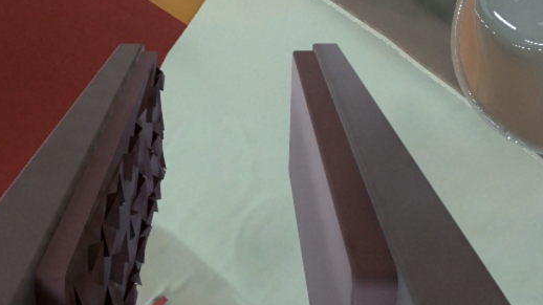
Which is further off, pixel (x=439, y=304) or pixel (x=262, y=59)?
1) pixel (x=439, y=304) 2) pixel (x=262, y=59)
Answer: 2)
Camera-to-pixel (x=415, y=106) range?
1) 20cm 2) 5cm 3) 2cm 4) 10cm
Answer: 1)
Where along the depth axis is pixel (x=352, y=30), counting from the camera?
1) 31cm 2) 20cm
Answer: 2)
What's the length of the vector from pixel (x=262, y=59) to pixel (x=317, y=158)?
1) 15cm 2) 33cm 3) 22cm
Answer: 1)
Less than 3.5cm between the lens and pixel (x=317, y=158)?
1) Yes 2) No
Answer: 2)
